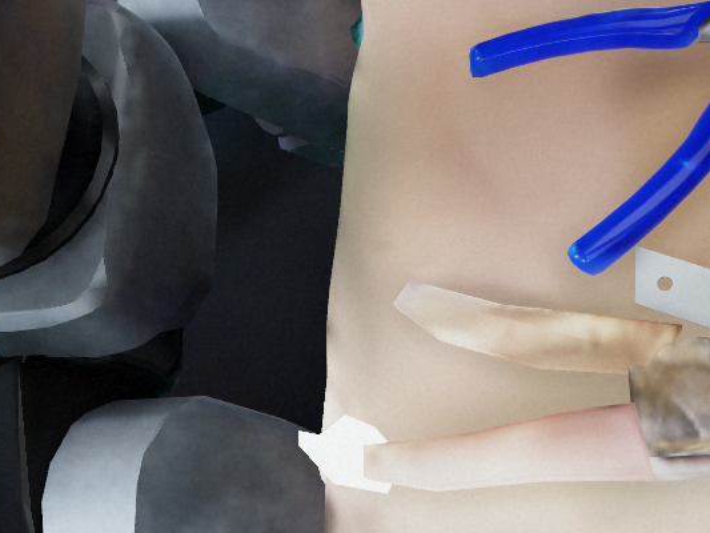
Q1. What's the range from the camera to the blue handled pliers at <642, 220>? Reply in plain English.
A1. Relative to the camera, the blue handled pliers at <642, 220> sits at a depth of 37.6 cm.

Q2. Please verify whether the lens is less than 57 cm from the spot at <60, 316>. Answer yes or no.
A2. yes

Q3. Is the spot at <135, 268> less than 100 cm out from the lens? Answer yes or no.
A3. yes

Q4. Find the distance between the spot at <622, 469> and the camera. Reply in plain English.
A4. Measured from the camera, the spot at <622, 469> is 34.9 cm away.

